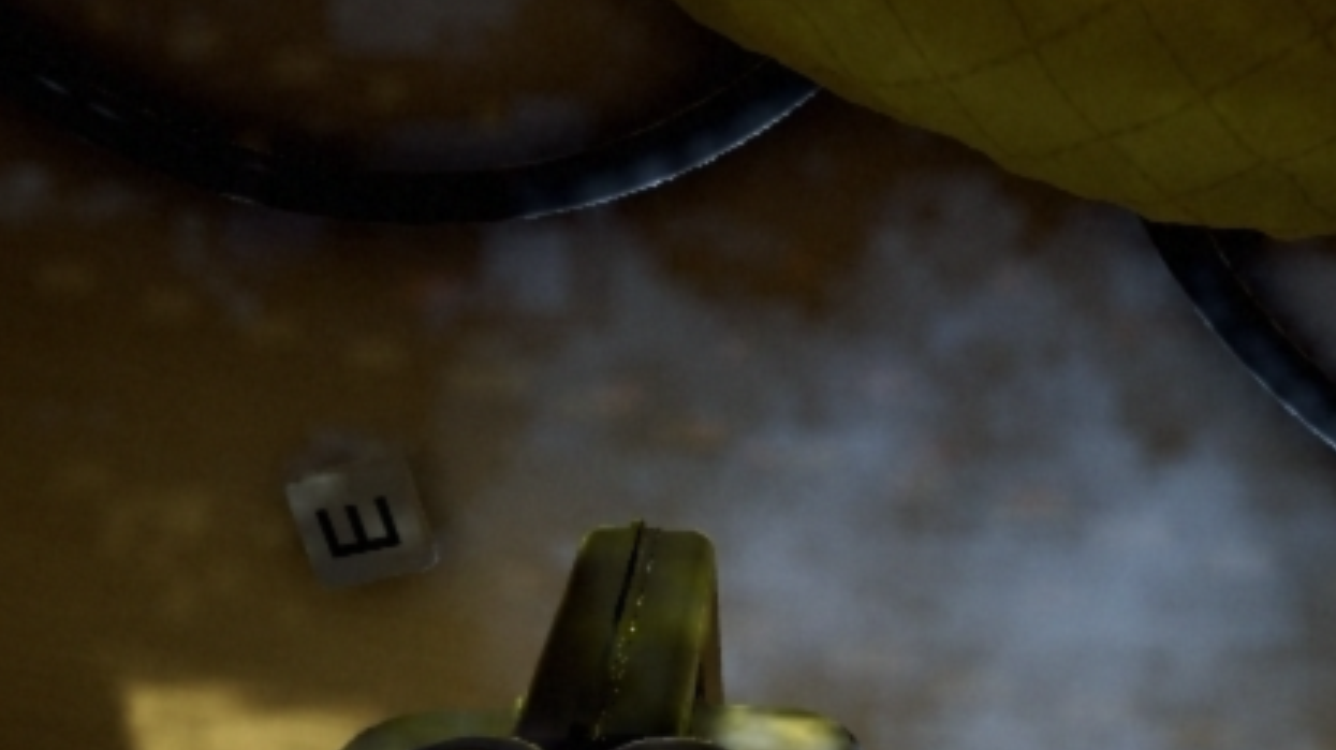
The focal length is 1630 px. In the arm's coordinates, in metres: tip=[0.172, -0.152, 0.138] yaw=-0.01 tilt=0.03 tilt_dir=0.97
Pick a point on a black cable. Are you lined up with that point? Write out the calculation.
Black cable: at (17, 78)
Going straight down, the gripper lands at: (726, 308)
Error right in the image ≈ -0.092 m
Error up in the image ≈ 0.034 m
Image right, in the arm's axes = (cos(yaw), sin(yaw)) = (cos(-0.01), sin(-0.01)) = (1.000, -0.010)
Image up, in the arm's axes = (-sin(yaw), cos(yaw)) = (0.010, 1.000)
Move = error right * image right + error up * image up = -0.092 * (1.000, -0.010) + 0.034 * (0.010, 1.000) = (-0.092, 0.035) m
Goal = tip + move = (0.172, -0.152) + (-0.092, 0.035) = (0.080, -0.117) m
Length of the move = sqrt((-0.092)^2 + 0.035^2) = 0.098 m
Lined up (within 0.02 m)? 0.098 >= 0.02, so no
